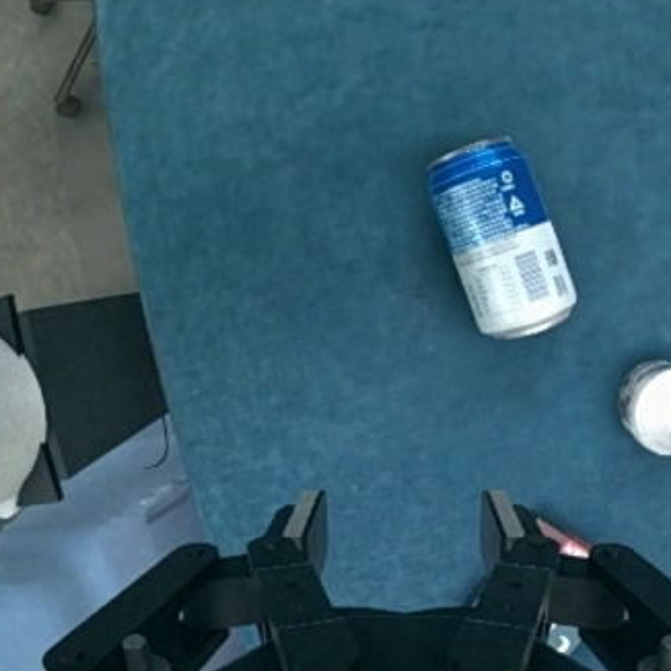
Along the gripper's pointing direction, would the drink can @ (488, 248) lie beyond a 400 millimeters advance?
no
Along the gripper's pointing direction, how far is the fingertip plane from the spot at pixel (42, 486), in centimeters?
23.5 centimeters
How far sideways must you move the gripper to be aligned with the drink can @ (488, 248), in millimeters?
48 millimeters to the right
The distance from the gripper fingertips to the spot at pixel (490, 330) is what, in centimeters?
19.7 centimeters
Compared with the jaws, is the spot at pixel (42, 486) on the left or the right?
left
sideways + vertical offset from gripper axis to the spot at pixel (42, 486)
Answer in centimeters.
29.3 centimeters to the left, 8.5 centimeters down
